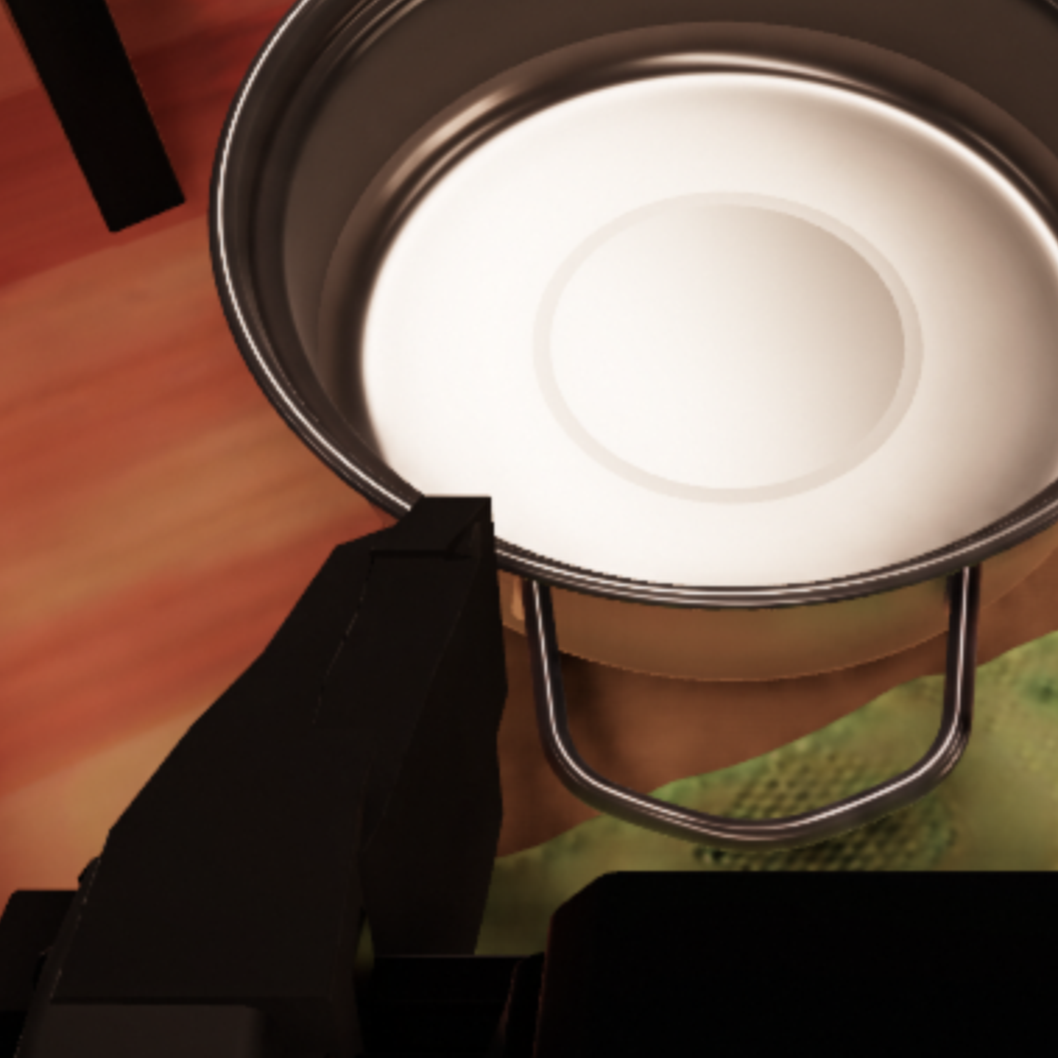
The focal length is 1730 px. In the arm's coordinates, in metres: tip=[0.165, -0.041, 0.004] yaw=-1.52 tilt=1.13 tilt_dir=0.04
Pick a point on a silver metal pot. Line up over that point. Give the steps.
Silver metal pot: at (785, 434)
Going straight down, the gripper lands at: (811, 768)
Error right in the picture ≈ -0.001 m
Error up in the picture ≈ 0.043 m
Picture right, in the arm's axes = (cos(yaw), sin(yaw)) = (cos(-1.52), sin(-1.52)) = (0.051, -0.999)
Picture up, in the arm's axes = (-sin(yaw), cos(yaw)) = (0.999, 0.051)
Move = error right * picture right + error up * picture up = -0.001 * (0.051, -0.999) + 0.043 * (0.999, 0.051) = (0.043, 0.003) m
Target = tip + move = (0.165, -0.041) + (0.043, 0.003) = (0.208, -0.038) m
Distance to move = sqrt(0.043^2 + 0.003^2) = 0.043 m
Lined up before moving (within 0.02 m)? 0.043 >= 0.02, so no
